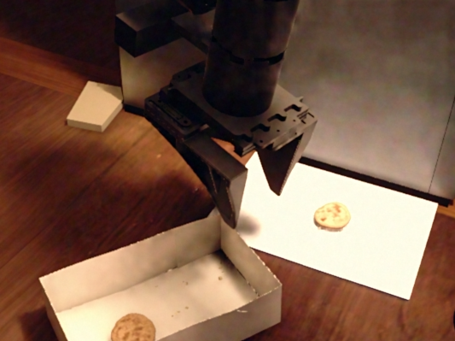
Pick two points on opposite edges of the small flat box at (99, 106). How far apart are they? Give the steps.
Actual size ~ 5.4 cm
Edges: (76, 102), (119, 111)
Size in the image = sqrt((119 - 76)**2 + (111 - 102)**2) = 44 px
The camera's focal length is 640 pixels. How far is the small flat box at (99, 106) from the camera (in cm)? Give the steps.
Distance = focal length * actual size / size in the image = 640 * 5.4 / 44 = 78.5 cm
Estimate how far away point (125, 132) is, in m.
0.765
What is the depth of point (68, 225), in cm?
63.4
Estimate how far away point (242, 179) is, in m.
0.491
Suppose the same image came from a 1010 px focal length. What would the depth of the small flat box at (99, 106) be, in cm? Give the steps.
Distance = focal length * actual size / size in the image = 1010 * 5.4 / 44 = 124.0 cm
